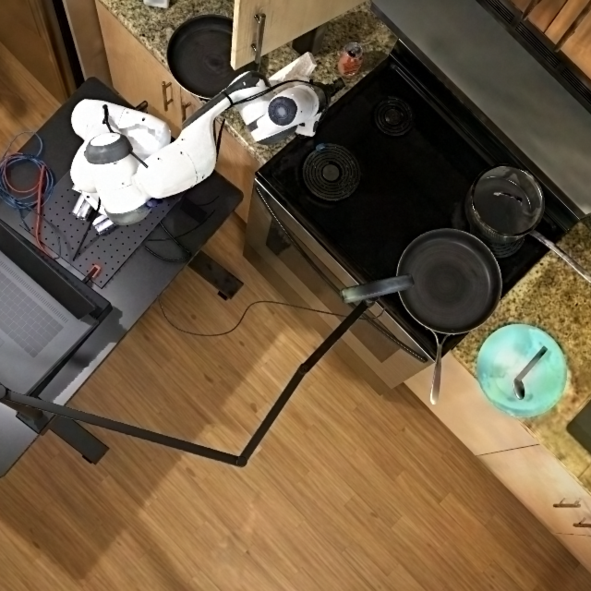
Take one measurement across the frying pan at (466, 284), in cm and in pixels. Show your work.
Actual span ≈ 25.5 cm
Edge pixels: (417, 321), (500, 297)
Apparent span = √((500 - 417)² + (321 - 297)²) = 86 px
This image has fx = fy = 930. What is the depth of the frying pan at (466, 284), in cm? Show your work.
Distance = focal length × actual span / apparent span = 930 × 25.5 / 86 = 275.8 cm
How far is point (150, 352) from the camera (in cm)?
350.4
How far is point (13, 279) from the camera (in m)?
2.569
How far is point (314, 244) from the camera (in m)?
2.756
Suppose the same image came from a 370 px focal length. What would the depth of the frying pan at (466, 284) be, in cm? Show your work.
Distance = focal length × actual span / apparent span = 370 × 25.5 / 86 = 109.7 cm
